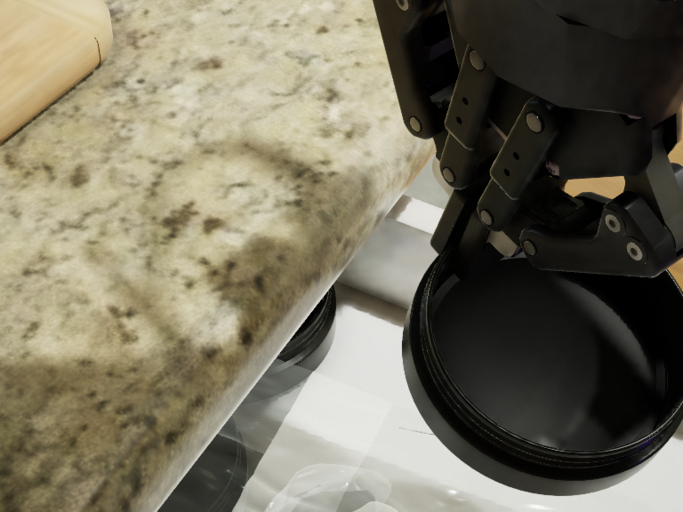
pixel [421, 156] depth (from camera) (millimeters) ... 594
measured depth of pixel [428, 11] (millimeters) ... 439
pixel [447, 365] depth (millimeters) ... 491
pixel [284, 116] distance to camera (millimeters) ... 582
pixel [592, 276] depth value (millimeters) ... 519
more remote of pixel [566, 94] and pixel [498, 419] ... pixel [498, 419]
